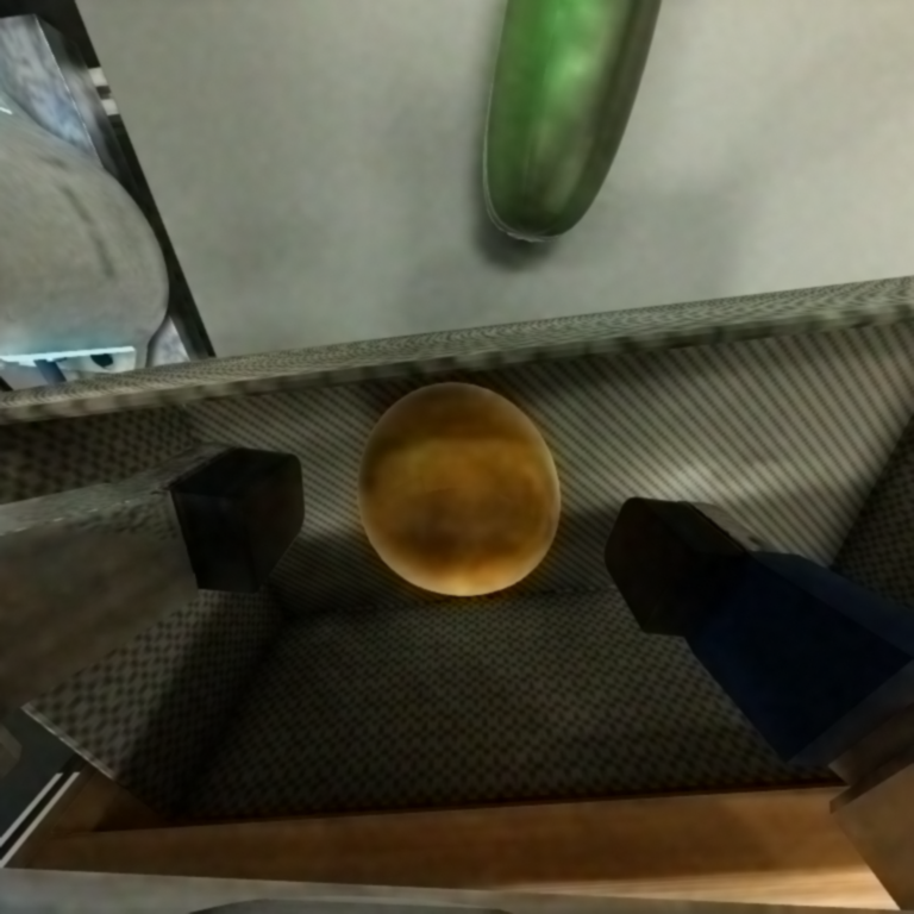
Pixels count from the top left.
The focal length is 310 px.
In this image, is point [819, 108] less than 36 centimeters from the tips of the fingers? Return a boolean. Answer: true
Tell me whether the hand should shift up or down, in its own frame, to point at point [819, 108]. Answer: up
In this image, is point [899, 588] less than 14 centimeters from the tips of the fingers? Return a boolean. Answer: false
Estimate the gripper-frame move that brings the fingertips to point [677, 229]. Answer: 11.6 centimeters right / 7.5 centimeters up / 14.9 centimeters forward
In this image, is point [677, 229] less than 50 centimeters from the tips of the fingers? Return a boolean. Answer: true
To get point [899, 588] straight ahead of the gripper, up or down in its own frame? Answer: down
